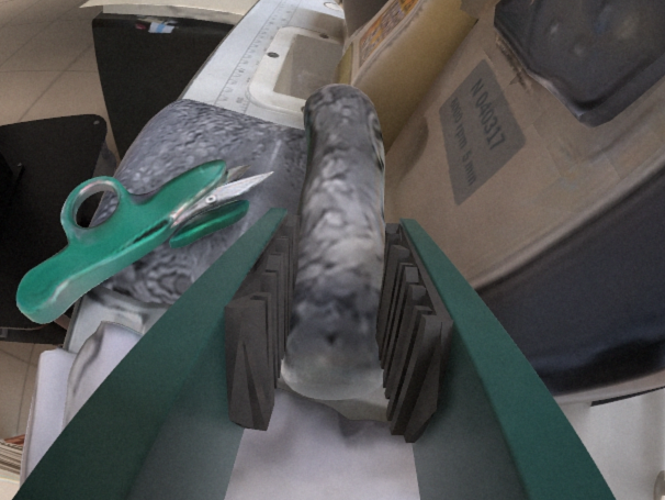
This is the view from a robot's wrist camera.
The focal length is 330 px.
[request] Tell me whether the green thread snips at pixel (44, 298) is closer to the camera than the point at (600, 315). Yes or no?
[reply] No
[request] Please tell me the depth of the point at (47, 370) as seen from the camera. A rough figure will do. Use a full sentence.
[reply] Looking through the camera, the point at (47, 370) is about 8 centimetres away.
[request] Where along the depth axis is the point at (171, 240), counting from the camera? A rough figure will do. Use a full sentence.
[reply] The camera sees the point at (171, 240) at a depth of 11 centimetres.
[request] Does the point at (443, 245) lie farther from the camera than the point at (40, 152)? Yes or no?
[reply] No
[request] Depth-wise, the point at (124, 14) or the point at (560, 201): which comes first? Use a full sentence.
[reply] The nearer to the camera, of the point at (124, 14) and the point at (560, 201), is the point at (560, 201).
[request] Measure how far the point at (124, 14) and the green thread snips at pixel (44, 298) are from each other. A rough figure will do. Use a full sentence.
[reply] The actual distance between the point at (124, 14) and the green thread snips at pixel (44, 298) is close to 71 centimetres.
